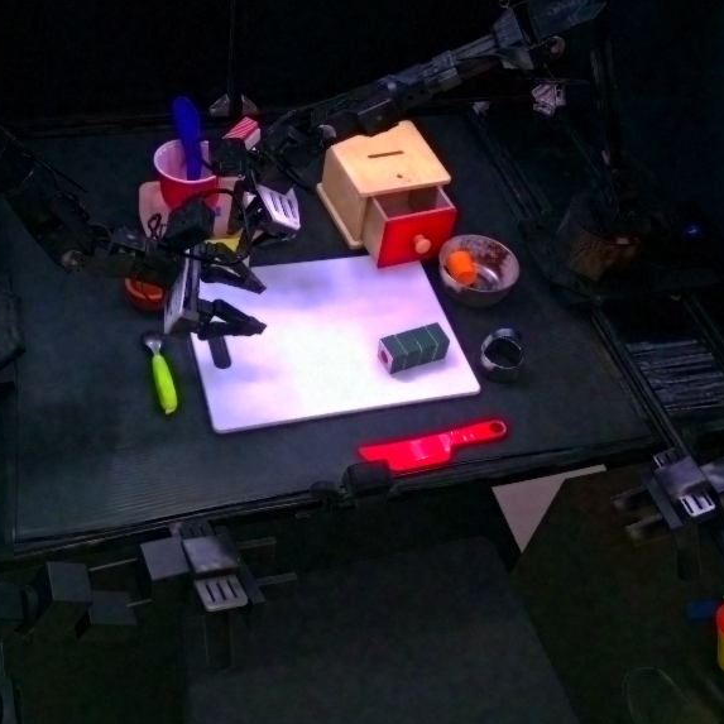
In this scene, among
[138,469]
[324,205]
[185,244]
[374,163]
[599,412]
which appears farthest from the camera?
[324,205]

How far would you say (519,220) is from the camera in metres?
1.438

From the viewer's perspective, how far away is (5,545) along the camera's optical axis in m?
0.996

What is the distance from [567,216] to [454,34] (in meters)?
0.426

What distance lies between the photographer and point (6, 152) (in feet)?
3.017

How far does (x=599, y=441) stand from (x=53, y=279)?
772 mm

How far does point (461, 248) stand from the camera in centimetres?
138.4

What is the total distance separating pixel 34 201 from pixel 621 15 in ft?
3.344

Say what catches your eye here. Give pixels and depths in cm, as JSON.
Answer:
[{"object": "round metal cutter", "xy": [506, 346], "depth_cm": 127.4}, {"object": "red knife", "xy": [401, 459], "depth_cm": 114.2}, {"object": "green handled spoon", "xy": [168, 388], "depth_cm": 113.9}, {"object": "metal bowl", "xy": [504, 262], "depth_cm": 137.5}, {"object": "wooden box", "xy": [397, 186], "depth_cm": 132.2}]

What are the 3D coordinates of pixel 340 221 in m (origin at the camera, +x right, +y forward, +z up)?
(-0.033, 1.408, 0.216)

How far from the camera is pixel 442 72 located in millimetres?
1119

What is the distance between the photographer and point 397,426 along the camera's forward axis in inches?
46.44

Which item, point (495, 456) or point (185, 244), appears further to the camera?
point (495, 456)

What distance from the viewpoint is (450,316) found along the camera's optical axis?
4.345 ft

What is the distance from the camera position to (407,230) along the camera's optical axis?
131.3cm

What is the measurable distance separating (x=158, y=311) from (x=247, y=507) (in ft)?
1.080

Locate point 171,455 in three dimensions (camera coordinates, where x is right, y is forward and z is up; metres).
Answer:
(-0.229, 1.100, -0.112)

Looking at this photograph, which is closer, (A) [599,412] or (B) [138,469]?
(B) [138,469]
